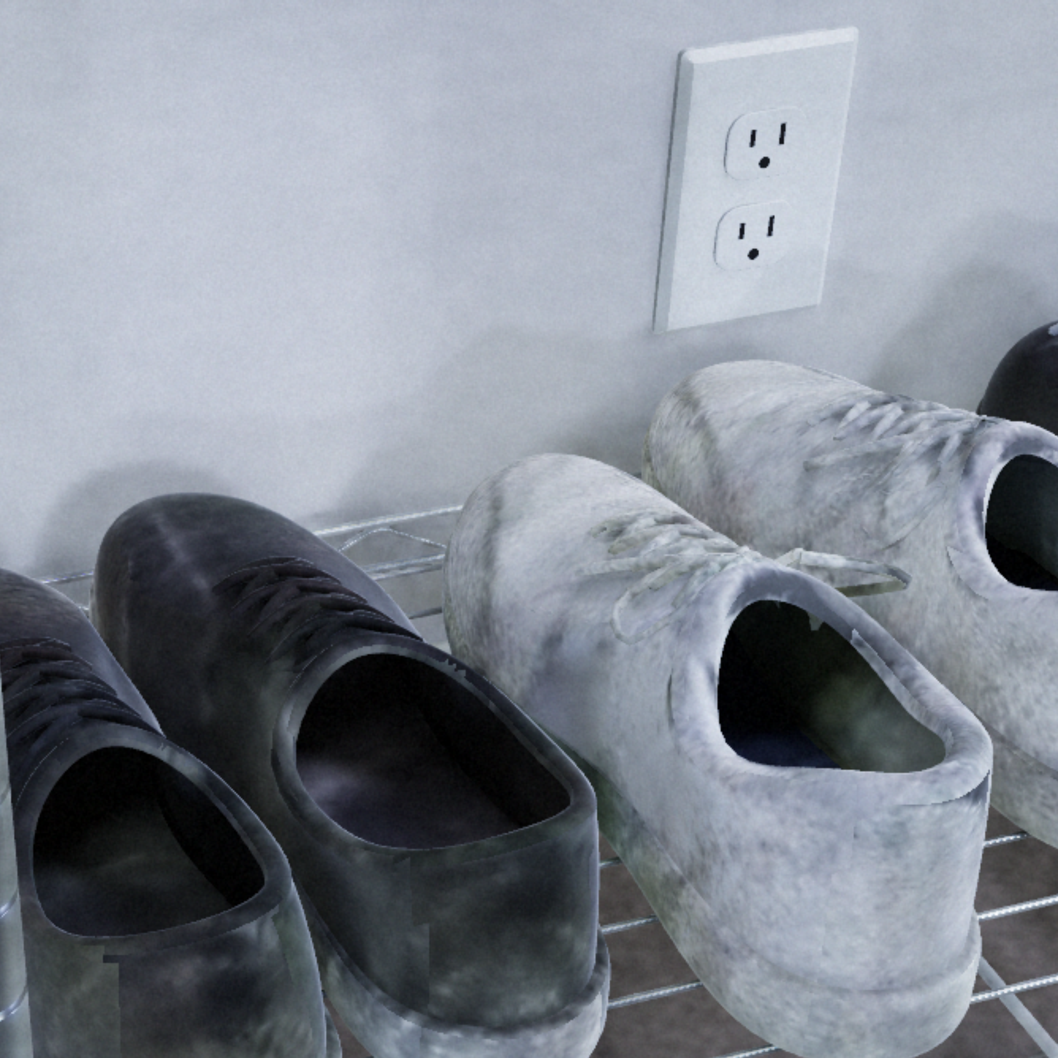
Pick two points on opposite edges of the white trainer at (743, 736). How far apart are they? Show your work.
True size ~ 10.9 cm
Endpoints: (607, 840), (885, 629)
Apparent size = sqrt((885 - 607)**2 + (840 - 629)**2) = 349 px
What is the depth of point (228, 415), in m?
0.91
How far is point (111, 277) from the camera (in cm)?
85.6
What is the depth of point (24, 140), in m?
0.82
